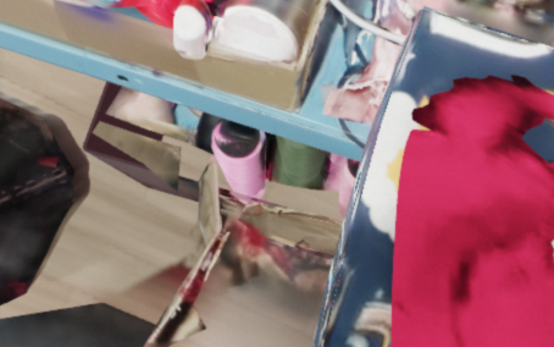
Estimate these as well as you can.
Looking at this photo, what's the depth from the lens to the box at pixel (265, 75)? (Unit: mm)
Somewhere near 296 mm.

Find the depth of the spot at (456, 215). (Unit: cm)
Around 12.6 cm.

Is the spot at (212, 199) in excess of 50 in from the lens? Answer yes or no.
No

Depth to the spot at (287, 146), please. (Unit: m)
The depth is 0.587 m.

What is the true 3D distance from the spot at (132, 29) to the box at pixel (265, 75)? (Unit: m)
0.078 m

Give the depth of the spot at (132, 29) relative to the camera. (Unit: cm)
About 29.4 cm from the camera.

